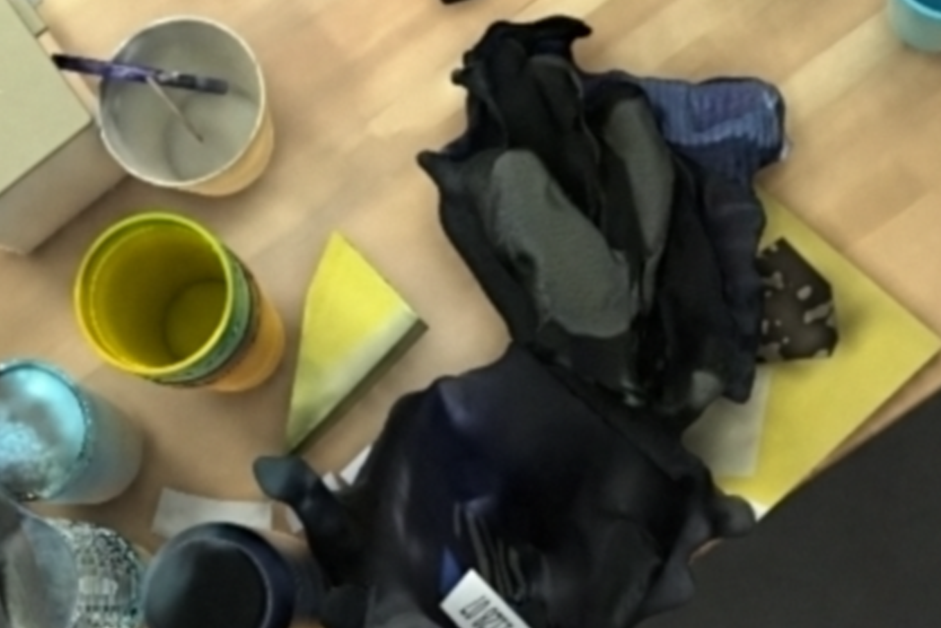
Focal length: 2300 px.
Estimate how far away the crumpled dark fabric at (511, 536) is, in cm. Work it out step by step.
Actual size: about 21.9 cm
Edges: (320, 624), (660, 469)
Apparent size = sqrt((660 - 320)^2 + (624 - 469)^2) = 374 px
Depth = focal length * actual size / apparent size = 2300 * 21.9 / 374 = 134.7 cm
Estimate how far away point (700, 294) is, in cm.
132.3
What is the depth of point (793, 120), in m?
1.387
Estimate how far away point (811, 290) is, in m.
1.361
